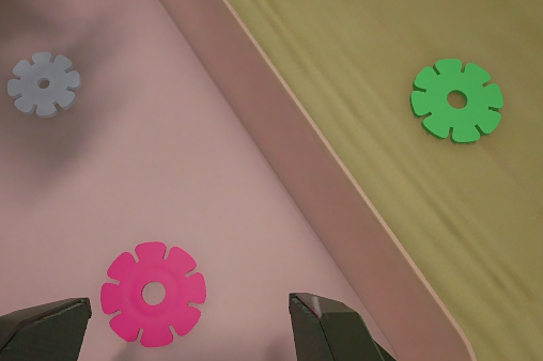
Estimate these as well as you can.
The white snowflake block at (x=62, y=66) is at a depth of 17.9 cm.
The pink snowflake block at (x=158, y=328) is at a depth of 15.5 cm.
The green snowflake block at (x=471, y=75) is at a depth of 18.3 cm.
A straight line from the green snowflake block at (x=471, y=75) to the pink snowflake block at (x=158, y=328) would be 18.1 cm long.
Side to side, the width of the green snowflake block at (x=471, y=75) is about 3.8 cm.
